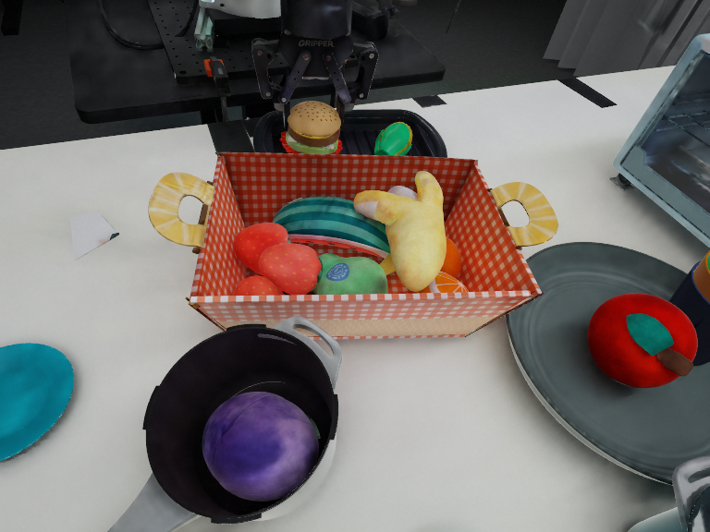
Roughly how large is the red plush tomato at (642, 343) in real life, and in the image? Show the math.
Physical size ≈ 7.8 cm
Endpoints: (642, 293), (642, 387)
Size in the image = 387 − 293 = 94 px
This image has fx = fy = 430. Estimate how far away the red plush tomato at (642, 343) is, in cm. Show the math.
Distance = focal length × physical size ÷ size in the image = 430 × 7.8 ÷ 94 = 35.7 cm
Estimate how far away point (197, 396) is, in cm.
31.6
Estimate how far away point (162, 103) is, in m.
0.61
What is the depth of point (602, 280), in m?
0.48
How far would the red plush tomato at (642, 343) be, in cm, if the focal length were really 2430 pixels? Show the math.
Distance = focal length × physical size ÷ size in the image = 2430 × 7.8 ÷ 94 = 201.6 cm
